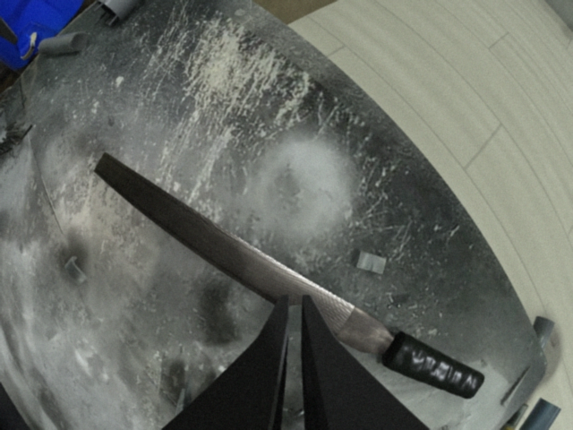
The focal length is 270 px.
From the viewpoint of this photo, point (x=21, y=126) is 172mm away.
Measured point to point, the small gray bent offcut at pixel (x=75, y=272) and point (x=308, y=292) are 166mm apart.
The direct distance between point (x=456, y=392) and point (x=21, y=126) works out to 439mm.
Relative to the camera, point (x=456, y=392) sits at a depth of 134mm.
